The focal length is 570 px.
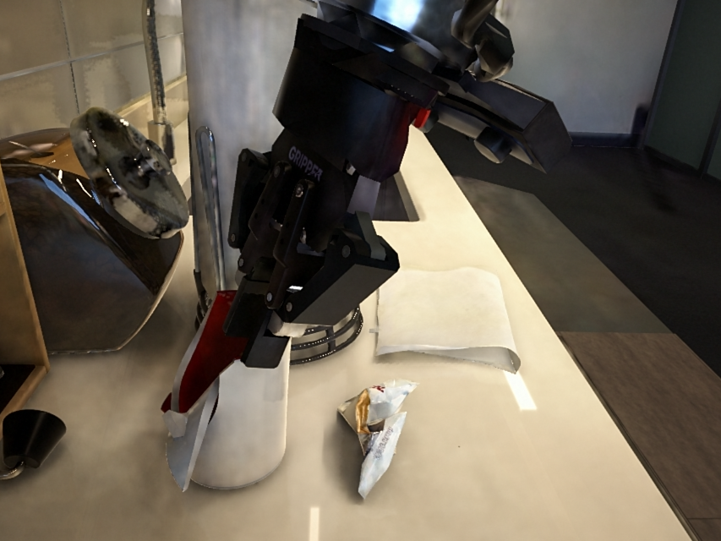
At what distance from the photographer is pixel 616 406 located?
6.131 ft

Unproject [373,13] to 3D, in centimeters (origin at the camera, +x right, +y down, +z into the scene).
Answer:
(0.5, -10.4, 23.3)

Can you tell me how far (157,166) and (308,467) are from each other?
0.941 feet

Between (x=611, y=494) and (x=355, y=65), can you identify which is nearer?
(x=355, y=65)

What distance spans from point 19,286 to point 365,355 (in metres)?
0.295

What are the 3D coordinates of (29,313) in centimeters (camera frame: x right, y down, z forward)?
(-26.7, 3.4, 46.0)

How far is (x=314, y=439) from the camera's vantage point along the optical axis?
16.99 inches

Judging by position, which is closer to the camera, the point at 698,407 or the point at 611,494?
the point at 611,494

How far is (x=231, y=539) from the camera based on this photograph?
350mm

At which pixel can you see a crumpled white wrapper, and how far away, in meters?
(376, 402), 0.417 meters

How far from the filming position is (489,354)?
1.789 feet

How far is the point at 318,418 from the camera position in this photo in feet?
1.490

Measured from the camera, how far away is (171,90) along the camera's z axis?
1.317m

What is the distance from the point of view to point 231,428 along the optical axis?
358mm

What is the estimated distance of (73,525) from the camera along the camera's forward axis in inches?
13.92

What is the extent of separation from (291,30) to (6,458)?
0.351 metres

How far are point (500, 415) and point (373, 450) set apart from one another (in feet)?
0.452

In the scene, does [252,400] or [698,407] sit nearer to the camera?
[252,400]

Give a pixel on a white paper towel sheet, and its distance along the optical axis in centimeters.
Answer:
[454, 305], 61.6 centimeters
